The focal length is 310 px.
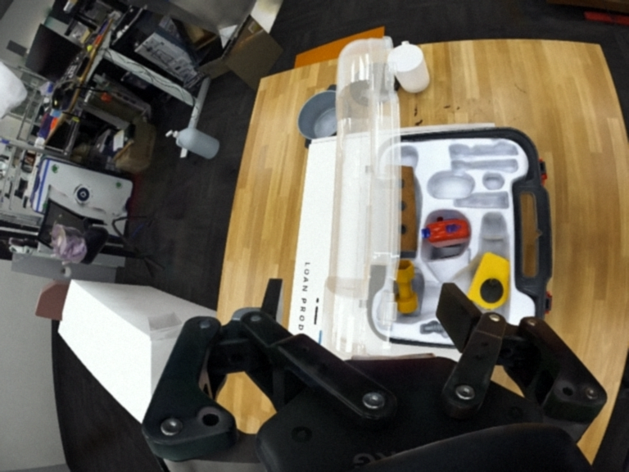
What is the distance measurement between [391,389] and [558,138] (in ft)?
1.896

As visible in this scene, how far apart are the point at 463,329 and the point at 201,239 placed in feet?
6.584

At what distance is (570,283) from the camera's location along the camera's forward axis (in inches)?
14.75

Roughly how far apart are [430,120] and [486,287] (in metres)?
0.366

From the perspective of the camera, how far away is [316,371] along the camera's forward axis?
7.8 centimetres

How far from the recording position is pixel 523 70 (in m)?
0.451

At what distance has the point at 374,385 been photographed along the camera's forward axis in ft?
0.239

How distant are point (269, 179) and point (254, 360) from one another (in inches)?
25.86

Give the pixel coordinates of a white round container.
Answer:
[409,59]

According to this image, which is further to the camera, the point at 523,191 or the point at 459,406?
the point at 523,191

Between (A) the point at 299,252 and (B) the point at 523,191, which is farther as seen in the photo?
(A) the point at 299,252

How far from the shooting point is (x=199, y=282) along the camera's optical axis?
1905mm

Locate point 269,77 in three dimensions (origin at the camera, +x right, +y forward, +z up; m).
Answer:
(-0.133, 0.808, 0.465)

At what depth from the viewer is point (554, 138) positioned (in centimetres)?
41.4

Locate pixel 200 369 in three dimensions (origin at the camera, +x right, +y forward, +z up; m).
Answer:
(-0.034, 0.081, -0.040)

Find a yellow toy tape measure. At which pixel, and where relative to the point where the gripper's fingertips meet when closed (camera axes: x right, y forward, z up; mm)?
[486,281], offset (181, 155, -26)

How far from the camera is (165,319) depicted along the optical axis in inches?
42.69

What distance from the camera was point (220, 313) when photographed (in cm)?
74.8

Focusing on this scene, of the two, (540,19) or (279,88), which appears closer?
(279,88)
